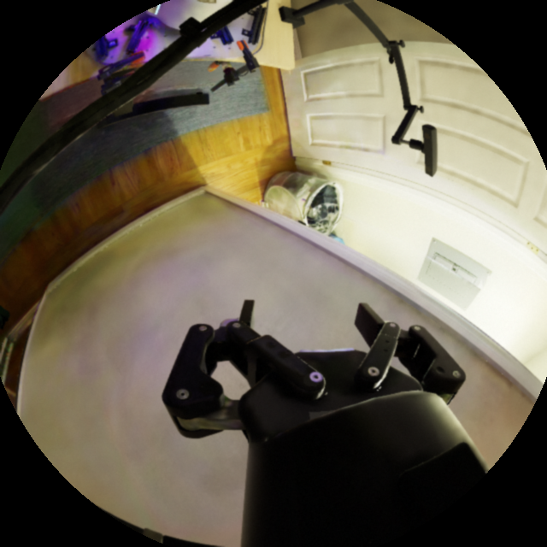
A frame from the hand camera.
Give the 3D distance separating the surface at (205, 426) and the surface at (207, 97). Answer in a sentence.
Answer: The direct distance between the surface at (205, 426) and the surface at (207, 97) works out to 1.389 metres.
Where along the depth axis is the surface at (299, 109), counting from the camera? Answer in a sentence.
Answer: The distance between the camera and the surface at (299, 109) comes out to 1.124 metres.
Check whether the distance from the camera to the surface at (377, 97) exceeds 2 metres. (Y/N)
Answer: N.
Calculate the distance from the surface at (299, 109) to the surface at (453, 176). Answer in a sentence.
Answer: The vector from the surface at (299, 109) to the surface at (453, 176) has a length of 1.118 metres.
